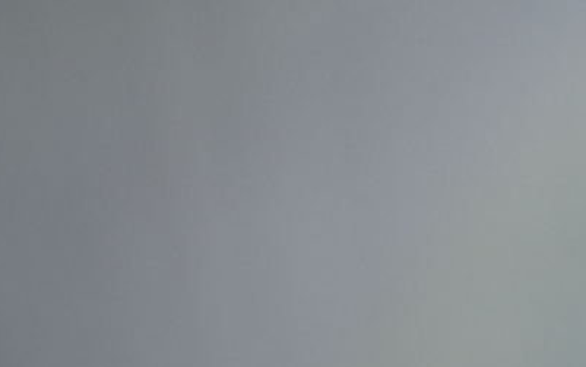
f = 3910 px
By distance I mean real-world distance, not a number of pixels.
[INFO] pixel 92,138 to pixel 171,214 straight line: 1.6 cm.
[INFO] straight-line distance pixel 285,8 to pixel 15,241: 4.3 cm.
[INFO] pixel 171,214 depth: 42.4 cm.
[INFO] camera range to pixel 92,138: 41.3 cm.
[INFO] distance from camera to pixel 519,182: 44.0 cm.
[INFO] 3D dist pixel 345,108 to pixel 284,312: 3.2 cm.
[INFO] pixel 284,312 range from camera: 44.0 cm.
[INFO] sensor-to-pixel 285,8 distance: 40.4 cm.
